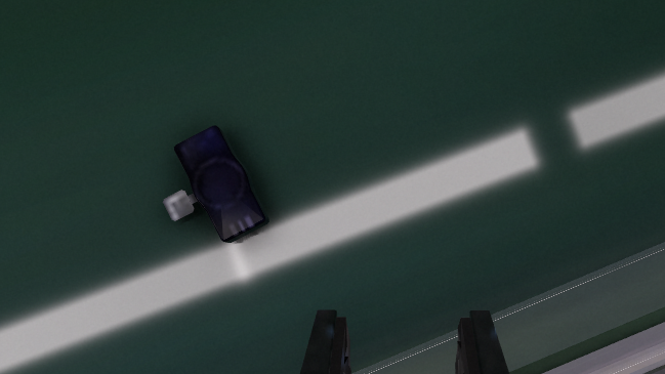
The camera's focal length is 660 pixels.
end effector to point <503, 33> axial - 10.7 cm
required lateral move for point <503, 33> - right
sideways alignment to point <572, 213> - right 5.4 cm
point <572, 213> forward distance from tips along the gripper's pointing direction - 7.7 cm
